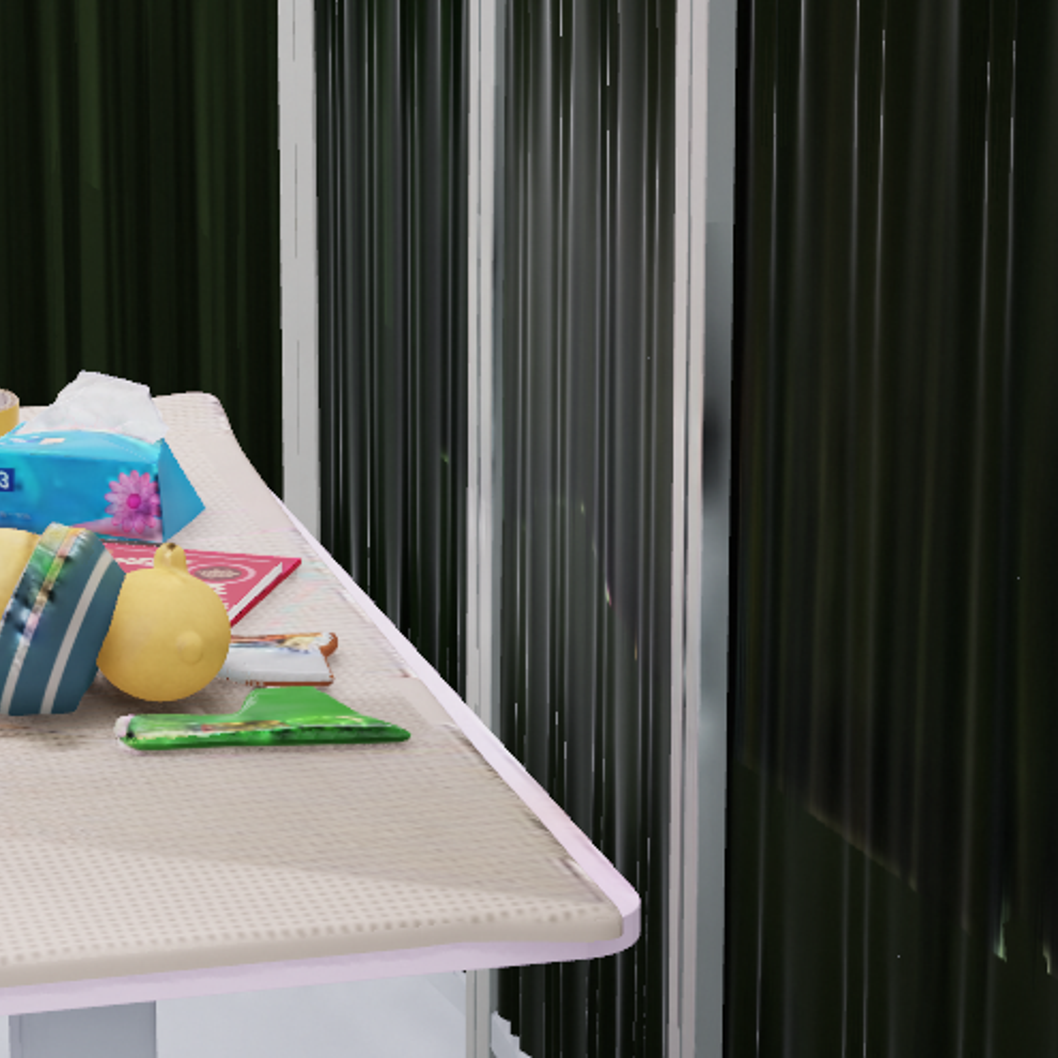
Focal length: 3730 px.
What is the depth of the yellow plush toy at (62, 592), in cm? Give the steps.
Actual size ~ 11.8 cm
Opposite edges: (55, 521), (74, 711)
Size in pixels = sqrt((74 - 55)**2 + (711 - 521)**2) = 191 px
Distance from the camera = focal length * actual size / size in pixels = 3730 * 11.8 / 191 = 230.4 cm
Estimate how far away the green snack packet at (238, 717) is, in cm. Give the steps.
Actual size ~ 14.9 cm
Opposite edges: (115, 721), (362, 714)
Size in pixels = sqrt((362 - 115)**2 + (721 - 714)**2) = 247 px
Distance from the camera = focal length * actual size / size in pixels = 3730 * 14.9 / 247 = 225.0 cm
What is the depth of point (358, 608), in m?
2.505
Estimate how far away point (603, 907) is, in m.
1.974
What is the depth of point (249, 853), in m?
2.062
